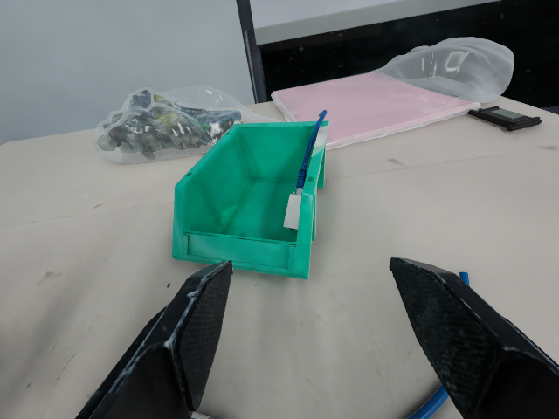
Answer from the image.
1. Is the blue cable at column 300, row 184 more than 10 cm from where the picture was taken? (yes/no)
Yes.
2. How much distance separates the camera from the point at column 165, row 243? Answer in a sentence.
The point at column 165, row 243 sits about 25.3 cm away.
3. How far back from the lens is the point at column 527, row 167? Tell me briefly.
Looks like 27.5 cm.
4. Find the distance between the point at column 258, row 327 and the camera. Tell me briefly.
Looks like 17.2 cm.
5. how much behind the point at column 322, row 314 is the point at column 101, row 297
Tell me briefly.
Close to 3.6 cm.
6. Where along the depth axis is the point at column 520, row 240, counting from the camera? Tell me briefly.
Maybe 20.1 cm.
